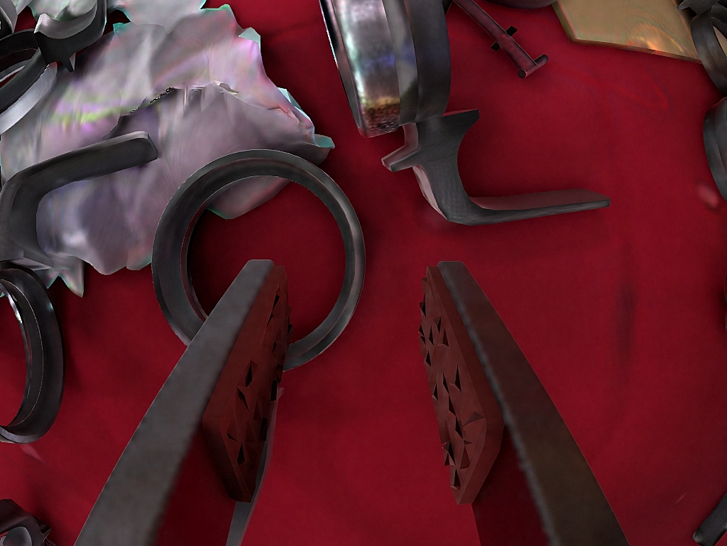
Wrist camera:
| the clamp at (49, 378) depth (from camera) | 122 mm |
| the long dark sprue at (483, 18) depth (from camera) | 122 mm |
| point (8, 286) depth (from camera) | 109 mm |
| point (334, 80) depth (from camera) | 134 mm |
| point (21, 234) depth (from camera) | 102 mm |
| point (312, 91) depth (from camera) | 134 mm |
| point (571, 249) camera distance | 135 mm |
